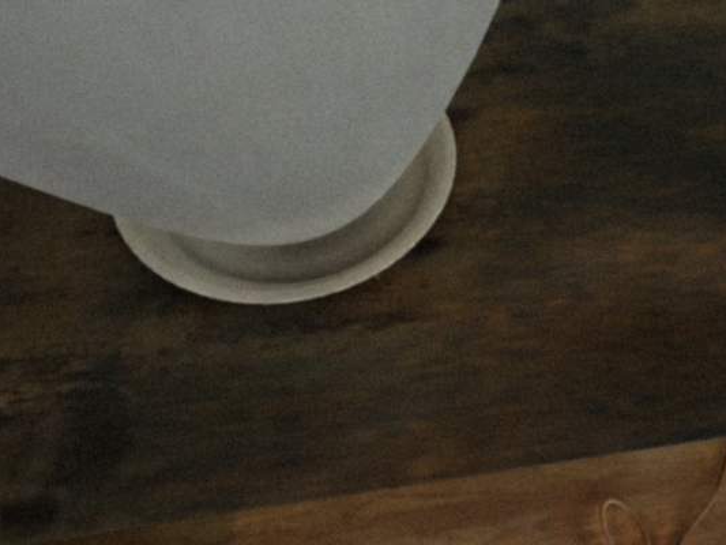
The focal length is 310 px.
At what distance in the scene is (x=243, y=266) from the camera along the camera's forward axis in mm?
141

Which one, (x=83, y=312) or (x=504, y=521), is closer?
(x=83, y=312)

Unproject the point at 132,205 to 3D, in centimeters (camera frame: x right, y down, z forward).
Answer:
(-4.8, -1.4, 7.0)

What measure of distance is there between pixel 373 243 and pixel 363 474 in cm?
9.2

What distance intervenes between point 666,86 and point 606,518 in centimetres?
94.1

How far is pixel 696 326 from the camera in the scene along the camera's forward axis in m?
0.12

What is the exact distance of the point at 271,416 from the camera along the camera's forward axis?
121 millimetres

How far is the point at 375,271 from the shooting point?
122 millimetres

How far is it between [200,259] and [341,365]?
79 millimetres

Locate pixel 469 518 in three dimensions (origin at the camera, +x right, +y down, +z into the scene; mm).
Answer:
(254, 578, 702)

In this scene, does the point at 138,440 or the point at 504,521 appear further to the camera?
the point at 504,521

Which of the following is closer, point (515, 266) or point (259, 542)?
point (515, 266)

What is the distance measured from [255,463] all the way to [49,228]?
5.95 inches

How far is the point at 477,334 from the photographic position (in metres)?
0.13

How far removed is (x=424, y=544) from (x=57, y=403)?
0.84 meters

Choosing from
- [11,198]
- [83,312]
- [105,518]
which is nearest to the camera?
[105,518]

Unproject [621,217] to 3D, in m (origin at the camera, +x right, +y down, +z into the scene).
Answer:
(0.132, -0.028, 0.144)

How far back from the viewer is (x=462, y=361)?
4.84 inches

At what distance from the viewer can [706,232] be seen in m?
0.14

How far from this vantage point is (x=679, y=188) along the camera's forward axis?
0.15 metres

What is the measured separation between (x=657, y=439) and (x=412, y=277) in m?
0.11

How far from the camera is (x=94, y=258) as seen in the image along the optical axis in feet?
0.51

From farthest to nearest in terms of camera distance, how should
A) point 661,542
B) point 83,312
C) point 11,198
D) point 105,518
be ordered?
point 661,542, point 11,198, point 83,312, point 105,518
